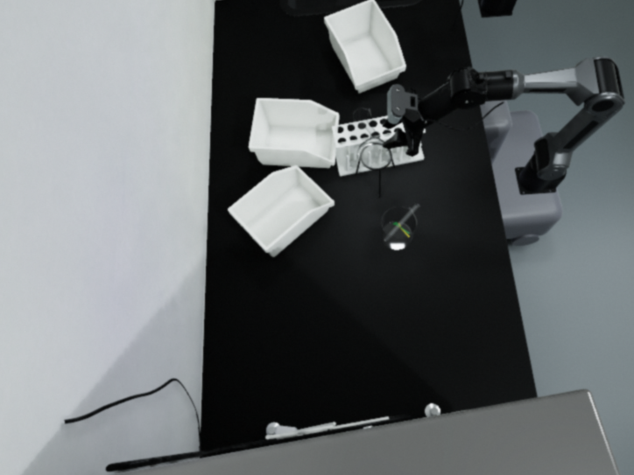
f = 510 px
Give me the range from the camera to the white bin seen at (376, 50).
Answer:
In this image, the depth of the white bin seen at (376, 50) is roughly 1.54 m.
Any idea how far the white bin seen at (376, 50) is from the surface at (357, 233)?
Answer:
The 3D distance between the white bin seen at (376, 50) and the surface at (357, 233) comes to 0.60 m.
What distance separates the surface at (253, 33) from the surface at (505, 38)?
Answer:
The actual distance between the surface at (253, 33) and the surface at (505, 38) is close to 1.38 m.
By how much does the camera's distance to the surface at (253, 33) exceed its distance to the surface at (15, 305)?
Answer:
The depth gap between the surface at (15, 305) and the farther surface at (253, 33) is 1.04 m.
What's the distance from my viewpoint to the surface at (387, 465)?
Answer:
From the look of it, the surface at (387, 465) is 0.50 m from the camera.
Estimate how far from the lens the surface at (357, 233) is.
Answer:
From the viewpoint of this photo, the surface at (357, 233) is 1.34 m away.
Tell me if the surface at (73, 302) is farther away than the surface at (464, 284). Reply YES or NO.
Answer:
NO
